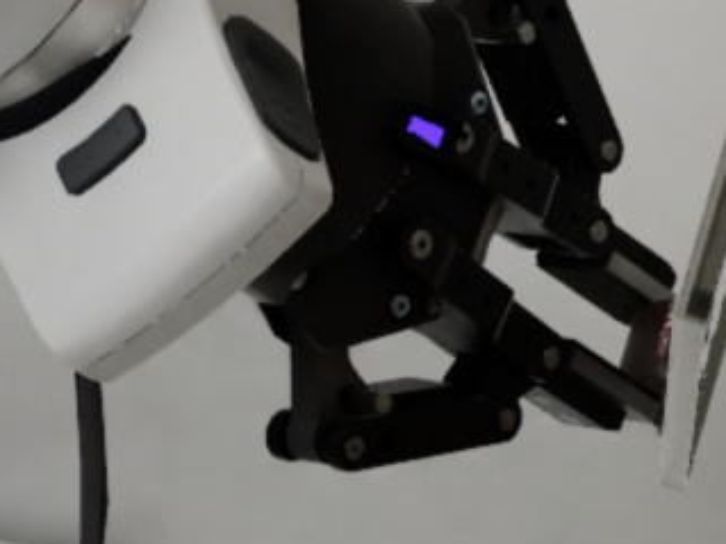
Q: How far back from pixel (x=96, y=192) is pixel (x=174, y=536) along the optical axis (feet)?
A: Something like 2.8 ft.
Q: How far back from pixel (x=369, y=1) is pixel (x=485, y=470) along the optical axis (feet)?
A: Something like 2.6 ft.
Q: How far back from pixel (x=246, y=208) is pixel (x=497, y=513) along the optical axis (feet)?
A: Something like 2.9 ft.
